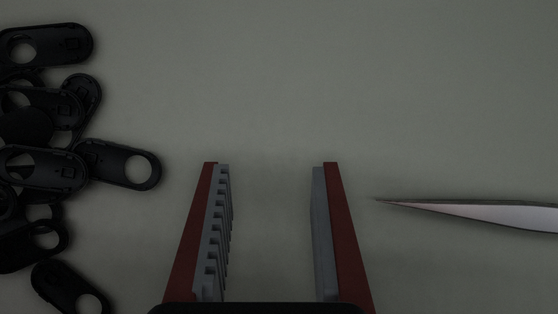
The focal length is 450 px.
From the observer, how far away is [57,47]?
6.06 inches

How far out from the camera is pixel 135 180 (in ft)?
0.522

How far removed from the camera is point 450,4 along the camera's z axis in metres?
0.152

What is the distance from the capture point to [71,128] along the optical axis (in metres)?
0.153

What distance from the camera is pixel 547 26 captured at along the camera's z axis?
15.2 cm

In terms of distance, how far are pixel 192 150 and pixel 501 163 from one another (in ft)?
0.353

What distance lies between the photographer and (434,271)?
0.159m

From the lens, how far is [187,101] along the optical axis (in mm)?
157

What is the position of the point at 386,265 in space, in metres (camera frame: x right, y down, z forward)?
(0.038, 0.038, 0.159)

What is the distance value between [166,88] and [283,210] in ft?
0.194

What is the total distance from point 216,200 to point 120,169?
0.203 ft

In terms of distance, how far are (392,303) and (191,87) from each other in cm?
10.4

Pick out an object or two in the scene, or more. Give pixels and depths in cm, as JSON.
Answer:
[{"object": "steel tweezers", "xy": [548, 216], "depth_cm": 15.0}, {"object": "black shell", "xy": [69, 45], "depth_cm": 15.4}]

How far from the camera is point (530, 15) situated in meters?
0.152

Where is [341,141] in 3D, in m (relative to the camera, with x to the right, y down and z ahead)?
(0.022, -0.005, 0.156)
